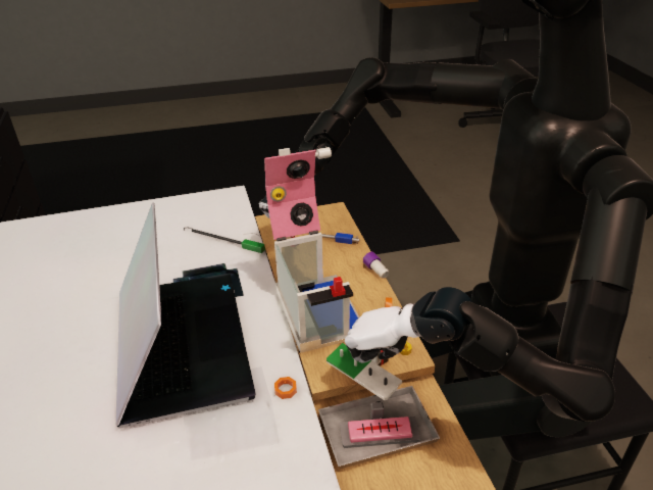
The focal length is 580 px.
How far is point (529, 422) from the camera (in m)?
1.327
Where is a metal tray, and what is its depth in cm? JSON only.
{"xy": [407, 398], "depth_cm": 112.5}
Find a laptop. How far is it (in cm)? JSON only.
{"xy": [161, 334], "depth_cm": 121.4}
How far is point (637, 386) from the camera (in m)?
1.466
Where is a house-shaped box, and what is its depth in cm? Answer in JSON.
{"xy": [309, 320], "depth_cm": 115.2}
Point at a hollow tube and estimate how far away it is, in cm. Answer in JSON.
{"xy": [377, 265], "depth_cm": 136.7}
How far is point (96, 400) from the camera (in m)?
1.098
